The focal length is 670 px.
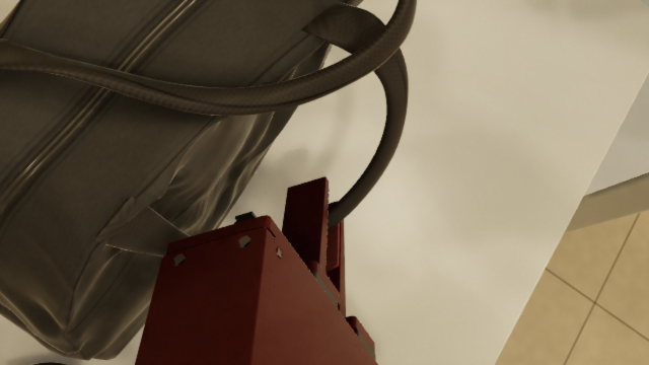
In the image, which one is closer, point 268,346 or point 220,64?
point 268,346

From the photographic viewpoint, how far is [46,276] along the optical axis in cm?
25.3

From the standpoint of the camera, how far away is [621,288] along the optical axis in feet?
4.811

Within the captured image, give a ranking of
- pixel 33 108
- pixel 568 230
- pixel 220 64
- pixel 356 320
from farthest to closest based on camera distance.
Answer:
pixel 568 230, pixel 356 320, pixel 220 64, pixel 33 108

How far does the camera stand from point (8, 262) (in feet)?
0.866

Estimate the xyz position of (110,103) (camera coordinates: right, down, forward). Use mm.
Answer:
(-81, -30, 252)

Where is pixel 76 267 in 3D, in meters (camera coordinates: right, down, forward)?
(-0.090, 0.031, 0.242)

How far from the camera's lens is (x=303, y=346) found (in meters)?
0.234

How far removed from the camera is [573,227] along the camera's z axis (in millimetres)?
1015

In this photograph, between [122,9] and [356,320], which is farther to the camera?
[356,320]

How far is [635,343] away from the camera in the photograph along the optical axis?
56.91 inches

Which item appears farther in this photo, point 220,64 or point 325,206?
point 325,206

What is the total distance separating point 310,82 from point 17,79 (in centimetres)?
10.5

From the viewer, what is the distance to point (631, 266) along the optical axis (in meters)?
1.483

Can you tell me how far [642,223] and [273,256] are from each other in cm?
147.7

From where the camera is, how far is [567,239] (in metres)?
1.466

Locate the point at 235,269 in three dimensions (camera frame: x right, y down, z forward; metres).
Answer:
(-0.030, 0.029, 0.225)

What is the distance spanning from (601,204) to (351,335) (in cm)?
72.6

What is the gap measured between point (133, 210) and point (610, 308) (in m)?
1.414

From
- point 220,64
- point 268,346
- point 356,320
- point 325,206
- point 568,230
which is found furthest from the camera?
point 568,230

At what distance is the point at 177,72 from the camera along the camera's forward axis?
259 millimetres

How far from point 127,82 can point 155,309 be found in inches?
3.10

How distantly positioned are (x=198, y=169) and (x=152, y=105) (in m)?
0.038
